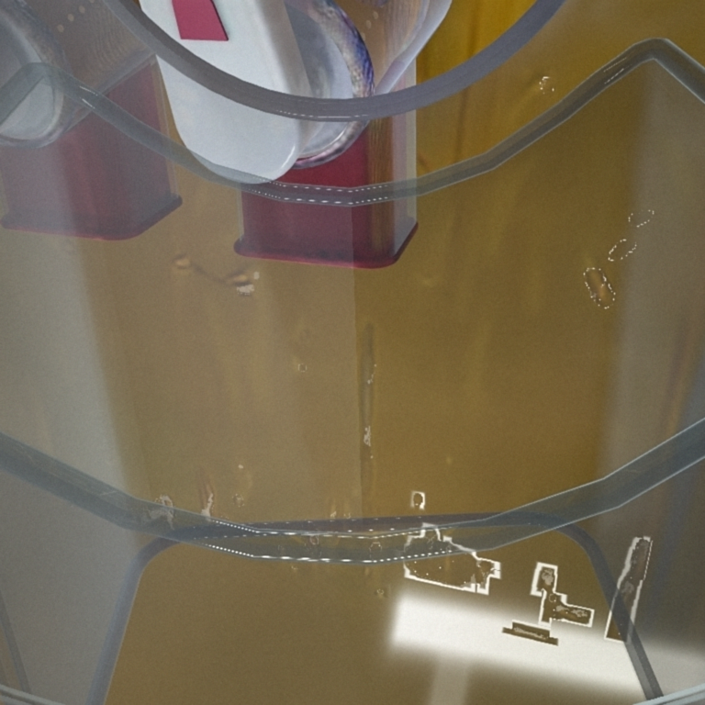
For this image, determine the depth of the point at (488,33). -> About 34.3 cm
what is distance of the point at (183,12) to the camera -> About 21.0 cm
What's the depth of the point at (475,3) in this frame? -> About 33.9 cm
